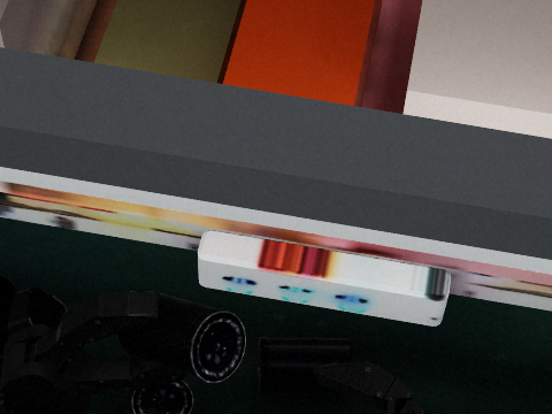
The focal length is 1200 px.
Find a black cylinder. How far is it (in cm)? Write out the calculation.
Pixel: (214, 357)
Edges: (149, 322), (243, 356)
Size in the image = √((243 − 149)² + (356 − 322)²) = 100 px
Real size ≈ 8.5 cm
Distance from the camera = focal length × real size / size in the image = 1200 × 8.5 / 100 = 102.0 cm
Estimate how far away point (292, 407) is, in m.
1.320
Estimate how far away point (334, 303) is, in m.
0.816
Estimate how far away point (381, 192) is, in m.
0.454
